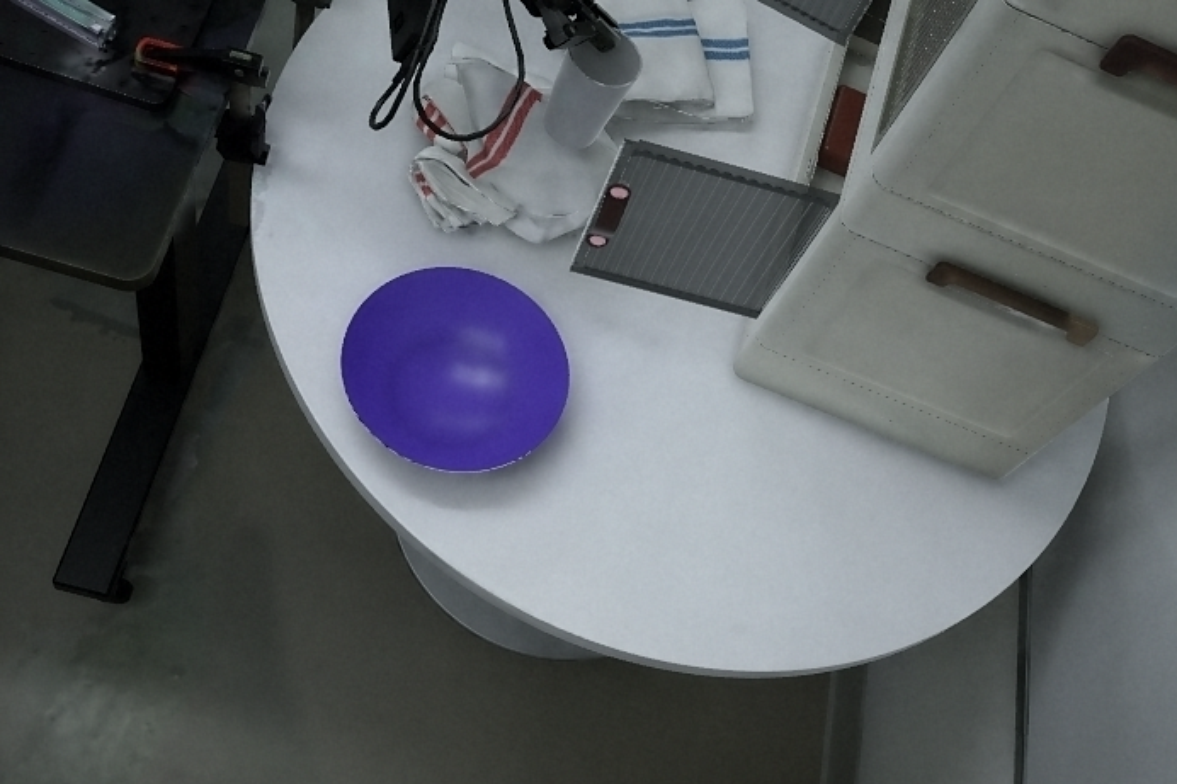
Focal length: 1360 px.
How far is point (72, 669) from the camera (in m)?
1.746
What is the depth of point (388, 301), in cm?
121.3
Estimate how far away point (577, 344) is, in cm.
129.6
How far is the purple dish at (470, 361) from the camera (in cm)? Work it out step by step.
True span ≈ 20.1 cm
Opposite edges: (340, 369), (569, 369)
Span in the image = 569 − 340 = 229 px
Distance from the camera = focal length × true span ÷ span in the image = 1360 × 20.1 ÷ 229 = 119.4 cm
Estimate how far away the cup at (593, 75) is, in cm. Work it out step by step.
True span ≈ 11.4 cm
Opposite edges: (551, 137), (624, 32)
Span in the image = √((624 − 551)² + (137 − 32)²) = 128 px
Distance from the camera = focal length × true span ÷ span in the image = 1360 × 11.4 ÷ 128 = 121.1 cm
